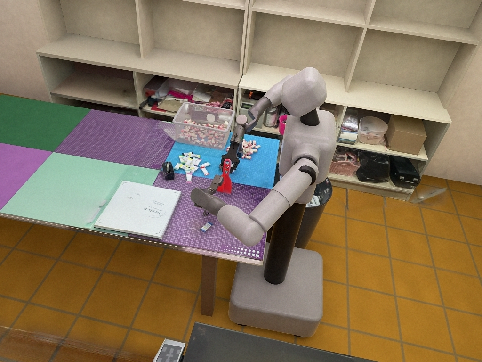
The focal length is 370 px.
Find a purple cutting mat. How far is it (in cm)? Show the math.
Location: (98, 131)
Opposite edges: (72, 130), (172, 147)
Size in pixels = √((172 − 72)² + (147 − 130)²) = 101 px
Actual size ≈ 59.2 cm
Distance = focal length × actual size / size in pixels = 370 × 59.2 / 101 = 216.9 cm
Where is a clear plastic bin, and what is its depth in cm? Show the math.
Location: (212, 140)
Opposite edges: (172, 120), (230, 130)
Size in pixels = √((230 − 172)² + (130 − 120)²) = 59 px
Actual size ≈ 32.8 cm
Distance = focal length × actual size / size in pixels = 370 × 32.8 / 59 = 205.7 cm
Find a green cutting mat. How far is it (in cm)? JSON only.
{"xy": [36, 119], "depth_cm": 216.5}
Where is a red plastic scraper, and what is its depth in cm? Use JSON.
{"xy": [225, 189], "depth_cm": 180.5}
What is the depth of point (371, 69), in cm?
286.4
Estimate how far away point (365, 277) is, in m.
2.513
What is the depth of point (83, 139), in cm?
206.7
